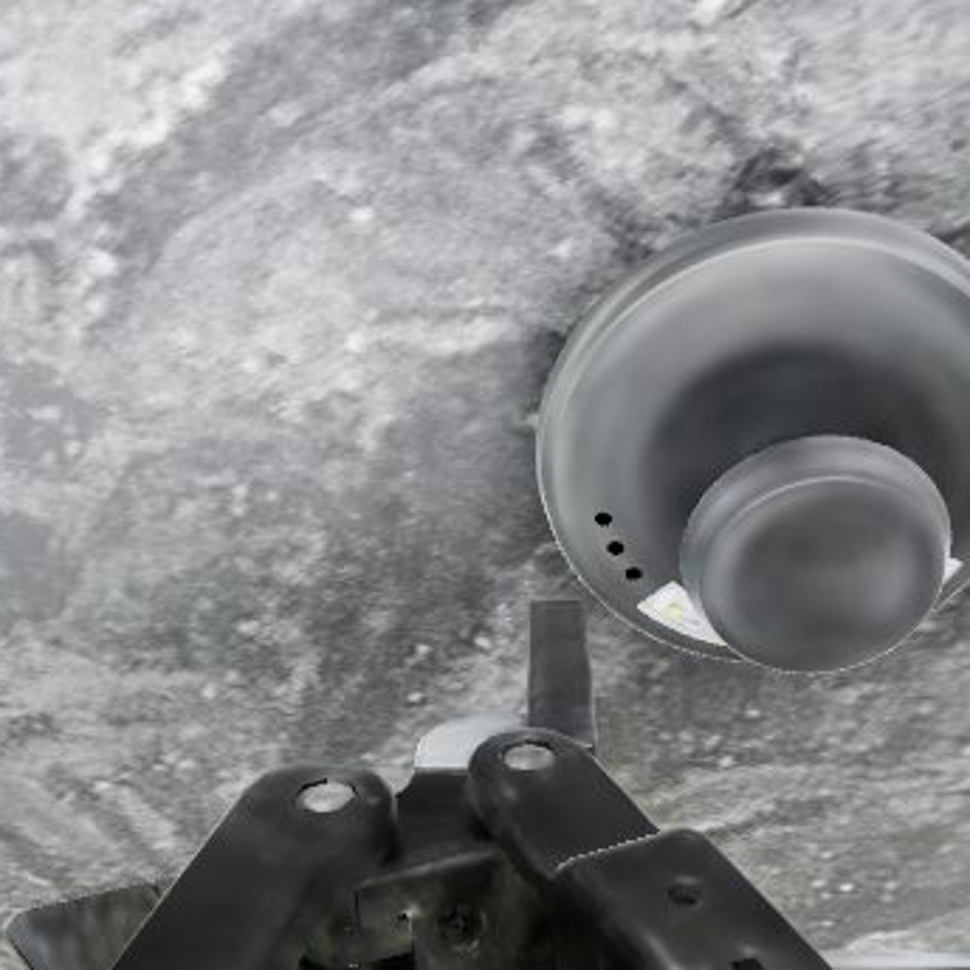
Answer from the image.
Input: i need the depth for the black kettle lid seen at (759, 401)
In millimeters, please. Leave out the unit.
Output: 195
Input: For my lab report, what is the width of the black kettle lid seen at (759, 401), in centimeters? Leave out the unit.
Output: 7.8
